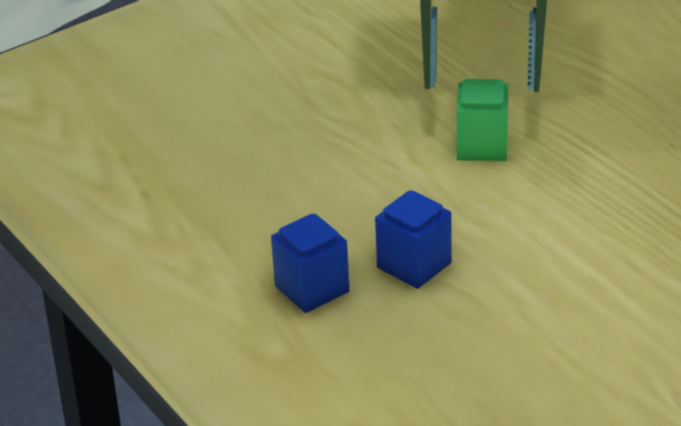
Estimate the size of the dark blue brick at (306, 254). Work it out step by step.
Real size ≈ 5.2 cm
Edge pixels: (291, 222), (329, 301)
Size in pixels = sqrt((329 - 291)^2 + (301 - 222)^2) = 88 px
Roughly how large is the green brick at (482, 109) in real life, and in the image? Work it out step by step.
Real size ≈ 5.2 cm
Edge pixels: (482, 79), (482, 160)
Size in pixels = 160 - 79 = 81 px
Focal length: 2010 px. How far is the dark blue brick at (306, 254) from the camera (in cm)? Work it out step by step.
Depth = focal length * real size / size in pixels = 2010 * 5.2 / 88 = 118.8 cm
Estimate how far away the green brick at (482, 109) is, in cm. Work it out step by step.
Depth = focal length * real size / size in pixels = 2010 * 5.2 / 81 = 129.0 cm
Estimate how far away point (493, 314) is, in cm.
116.6
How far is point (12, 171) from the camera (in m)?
1.296
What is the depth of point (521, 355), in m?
1.137
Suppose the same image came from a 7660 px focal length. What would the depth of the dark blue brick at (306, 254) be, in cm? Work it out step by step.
Depth = focal length * real size / size in pixels = 7660 * 5.2 / 88 = 452.6 cm
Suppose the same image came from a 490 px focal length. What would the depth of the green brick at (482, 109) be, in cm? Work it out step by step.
Depth = focal length * real size / size in pixels = 490 * 5.2 / 81 = 31.5 cm
